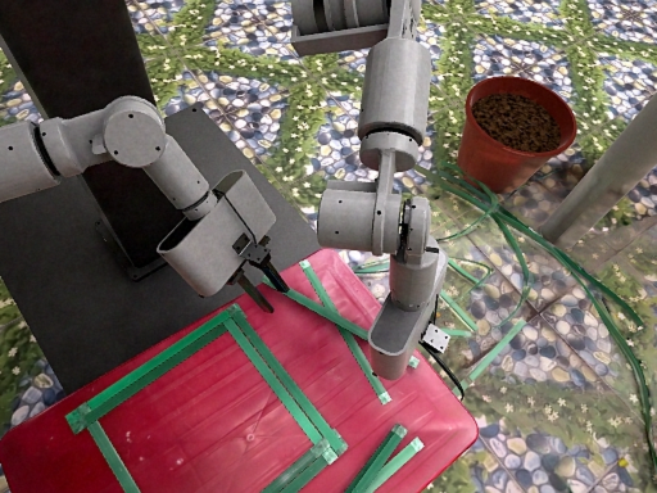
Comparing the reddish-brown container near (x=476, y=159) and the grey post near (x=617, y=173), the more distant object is the reddish-brown container.
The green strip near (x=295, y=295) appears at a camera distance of 76 cm.
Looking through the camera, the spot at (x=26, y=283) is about 93 cm away.
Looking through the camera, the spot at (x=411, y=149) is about 46 cm away.
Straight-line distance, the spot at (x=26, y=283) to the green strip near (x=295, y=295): 57 cm.
